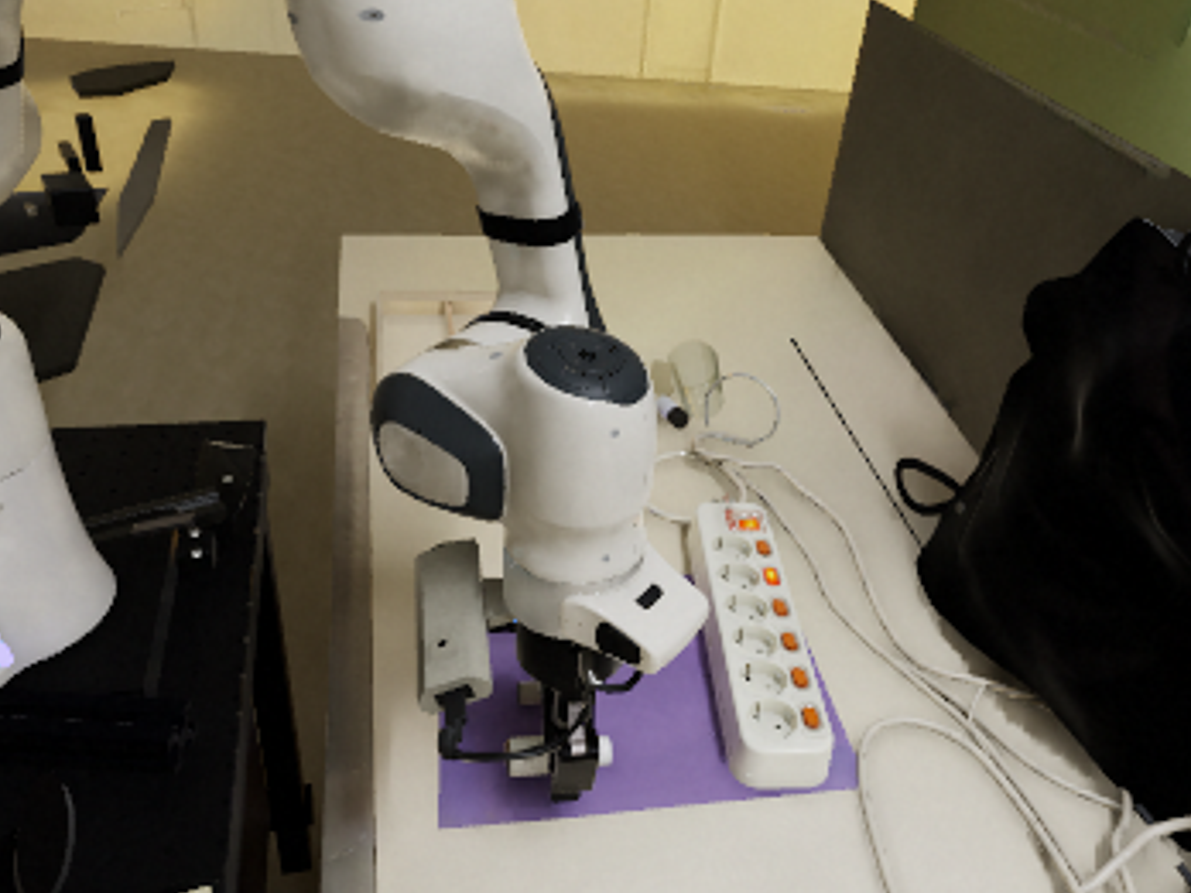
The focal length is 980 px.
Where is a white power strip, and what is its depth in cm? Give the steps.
Pixel: (785, 699)
Endpoints: (708, 653), (803, 635)
Apparent span = √((803 − 708)² + (653 − 635)²) = 97 px
True span ≈ 8.3 cm
Depth = focal length × true span / apparent span = 980 × 8.3 / 97 = 83.9 cm
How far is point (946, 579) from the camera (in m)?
0.947
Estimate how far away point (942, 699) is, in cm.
85.2
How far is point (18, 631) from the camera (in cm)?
67.3
